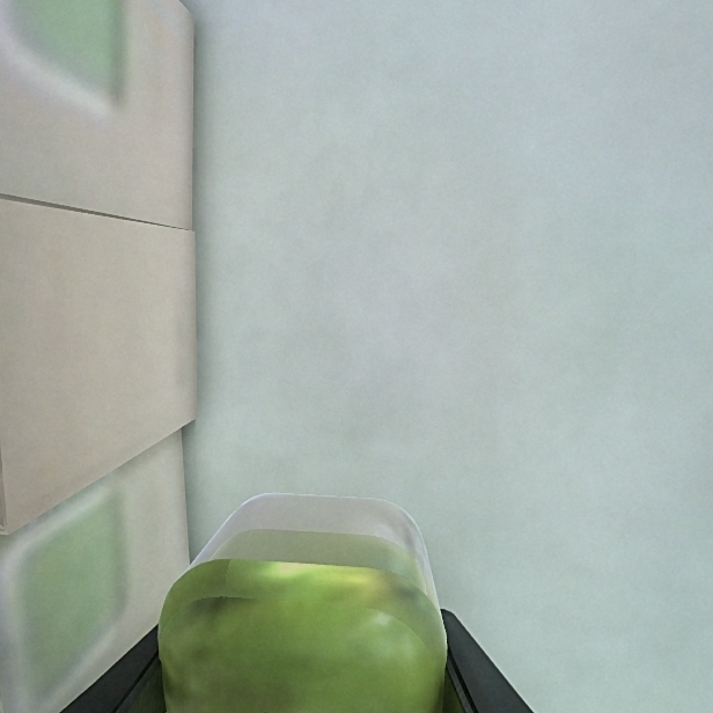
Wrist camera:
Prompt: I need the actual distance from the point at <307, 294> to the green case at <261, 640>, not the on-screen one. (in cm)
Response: 8.1

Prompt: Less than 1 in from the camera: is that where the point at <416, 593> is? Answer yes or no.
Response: no

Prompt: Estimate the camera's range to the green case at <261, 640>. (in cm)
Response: 7.2

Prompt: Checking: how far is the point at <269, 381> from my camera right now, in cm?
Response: 13.5

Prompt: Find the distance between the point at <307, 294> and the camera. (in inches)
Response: 5.1

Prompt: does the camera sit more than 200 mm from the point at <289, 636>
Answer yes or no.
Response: no

